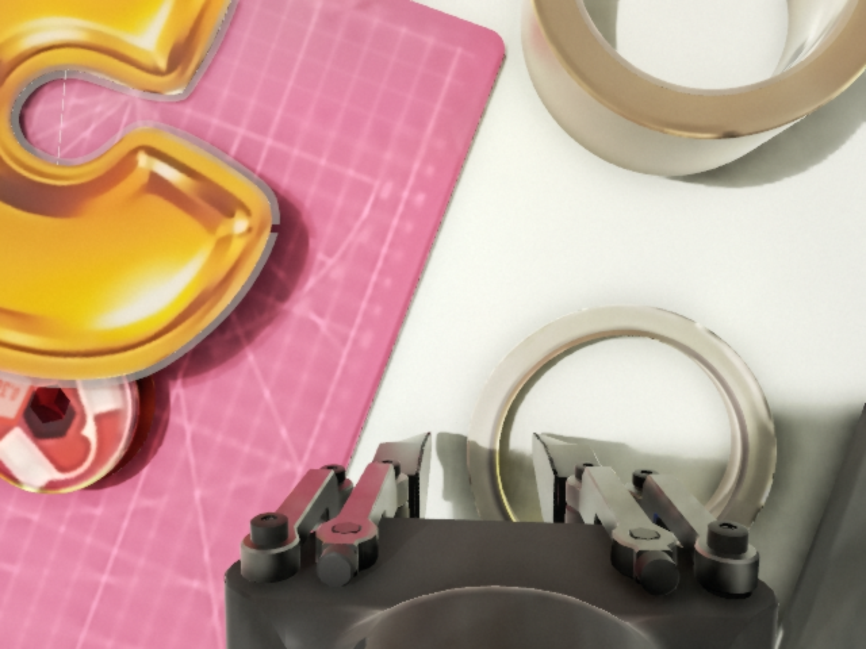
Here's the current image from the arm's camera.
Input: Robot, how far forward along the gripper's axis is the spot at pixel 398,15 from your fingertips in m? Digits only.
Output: 0.024
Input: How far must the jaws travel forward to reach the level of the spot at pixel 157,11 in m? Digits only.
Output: 0.021
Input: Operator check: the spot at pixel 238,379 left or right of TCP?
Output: left
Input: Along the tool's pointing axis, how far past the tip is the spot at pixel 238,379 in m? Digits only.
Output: 0.007
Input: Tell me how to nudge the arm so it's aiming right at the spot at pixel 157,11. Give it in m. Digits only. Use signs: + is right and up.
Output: (-0.111, 0.143)
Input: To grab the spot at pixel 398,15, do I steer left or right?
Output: left
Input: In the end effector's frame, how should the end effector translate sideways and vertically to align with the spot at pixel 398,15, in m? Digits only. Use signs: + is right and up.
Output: (-0.029, 0.141)
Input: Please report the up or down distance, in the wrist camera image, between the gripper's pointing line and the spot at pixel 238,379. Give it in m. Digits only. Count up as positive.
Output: 0.019
